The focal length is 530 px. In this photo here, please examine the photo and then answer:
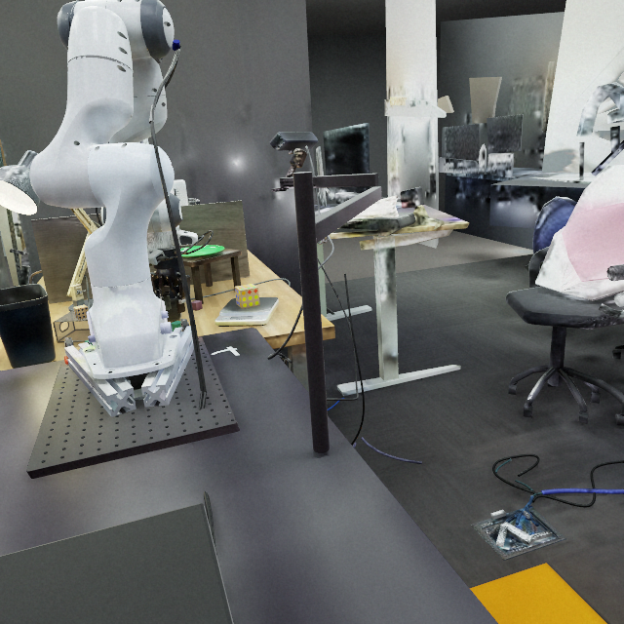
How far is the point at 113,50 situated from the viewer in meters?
0.925

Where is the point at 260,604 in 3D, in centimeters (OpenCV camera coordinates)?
(-5.0, 28.8, 52.0)

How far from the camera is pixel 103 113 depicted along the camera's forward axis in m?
0.925

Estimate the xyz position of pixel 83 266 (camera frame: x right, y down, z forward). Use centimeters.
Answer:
(-75.2, -14.9, 174.0)

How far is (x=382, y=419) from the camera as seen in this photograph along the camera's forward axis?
236.0cm

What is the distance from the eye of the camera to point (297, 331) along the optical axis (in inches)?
55.39

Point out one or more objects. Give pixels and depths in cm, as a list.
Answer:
- large wooden puzzle cube [252,298]: 154.7 cm
- digital scale [236,319]: 147.7 cm
- small dark brown stool [232,254]: 175.6 cm

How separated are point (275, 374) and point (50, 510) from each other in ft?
1.535

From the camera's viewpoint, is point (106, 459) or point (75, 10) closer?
point (106, 459)

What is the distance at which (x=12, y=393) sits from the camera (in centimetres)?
104.2

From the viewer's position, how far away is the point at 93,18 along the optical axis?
917 millimetres

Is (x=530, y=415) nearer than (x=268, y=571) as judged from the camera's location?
No

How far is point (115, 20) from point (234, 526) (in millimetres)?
869

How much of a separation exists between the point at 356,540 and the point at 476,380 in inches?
87.45

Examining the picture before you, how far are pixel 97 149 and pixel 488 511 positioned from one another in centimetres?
157.8

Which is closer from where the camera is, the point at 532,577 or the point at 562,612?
the point at 562,612

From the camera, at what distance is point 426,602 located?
0.510 m

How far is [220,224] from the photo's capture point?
194.4 centimetres
